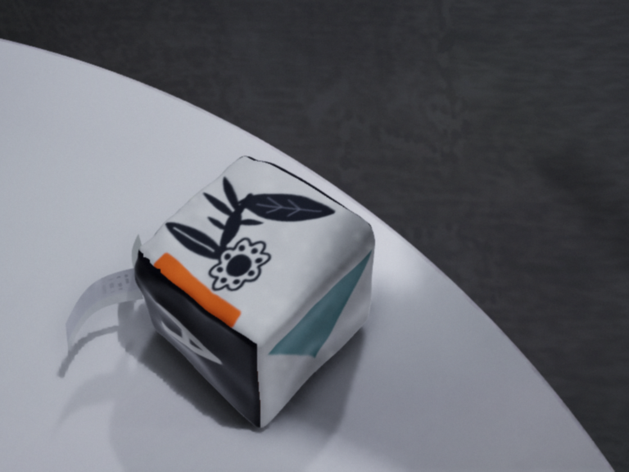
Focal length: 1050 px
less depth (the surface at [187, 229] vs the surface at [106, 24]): the surface at [187, 229]
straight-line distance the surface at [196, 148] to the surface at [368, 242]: 15.8 cm
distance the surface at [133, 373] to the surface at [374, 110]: 115.9 cm
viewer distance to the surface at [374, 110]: 160.6 cm
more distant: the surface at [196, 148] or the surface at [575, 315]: the surface at [575, 315]
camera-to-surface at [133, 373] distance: 49.0 cm
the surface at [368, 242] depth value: 45.0 cm
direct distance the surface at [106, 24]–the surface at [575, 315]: 87.0 cm
